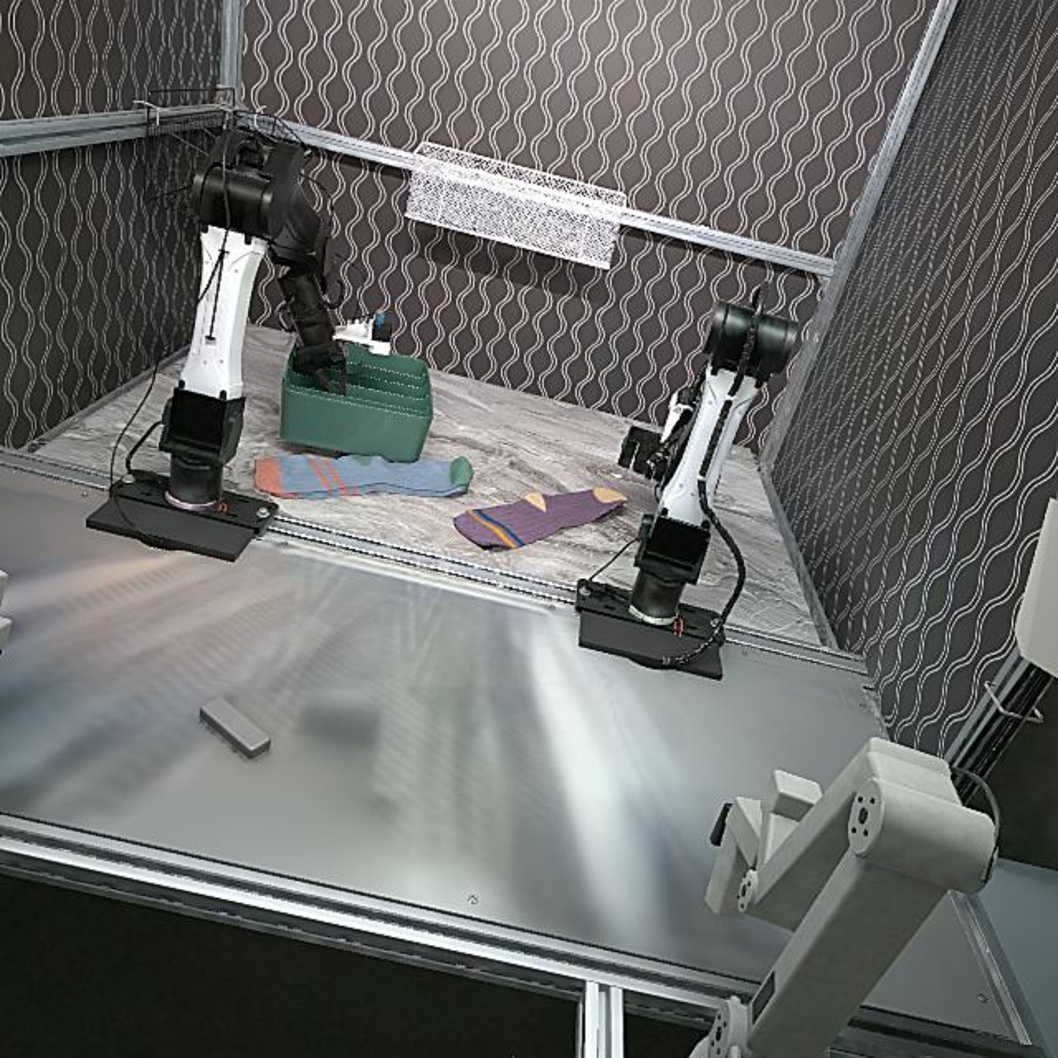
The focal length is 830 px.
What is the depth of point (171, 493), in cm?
104.7
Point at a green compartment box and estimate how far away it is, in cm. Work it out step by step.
Location: (381, 414)
Endpoints: (281, 385), (432, 413)
Apparent span = sqrt((432 - 281)^2 + (413 - 385)^2) = 154 px
Real span: about 23.5 cm
Distance = focal length * real span / apparent span = 830 * 23.5 / 154 = 126.7 cm
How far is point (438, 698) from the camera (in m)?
0.874
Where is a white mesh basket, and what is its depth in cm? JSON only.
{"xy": [478, 233], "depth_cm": 151.9}
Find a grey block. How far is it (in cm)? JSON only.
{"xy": [225, 716], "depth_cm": 76.7}
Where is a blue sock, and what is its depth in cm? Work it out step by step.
Location: (311, 476)
Endpoints: (254, 474), (474, 474)
Apparent span = 474 - 254 = 220 px
Real span: about 32.4 cm
Distance = focal length * real span / apparent span = 830 * 32.4 / 220 = 122.2 cm
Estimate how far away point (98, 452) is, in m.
1.156
